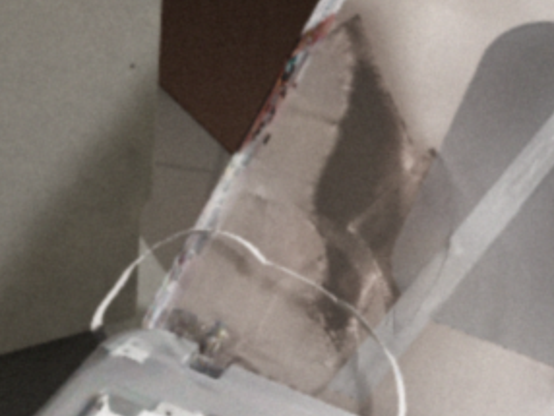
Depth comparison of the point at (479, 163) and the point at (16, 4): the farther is the point at (16, 4).
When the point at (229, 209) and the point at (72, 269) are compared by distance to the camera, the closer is the point at (229, 209).
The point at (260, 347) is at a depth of 43.8 cm.
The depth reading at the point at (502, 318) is 43.3 cm.
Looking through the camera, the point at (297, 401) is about 40.7 cm away.
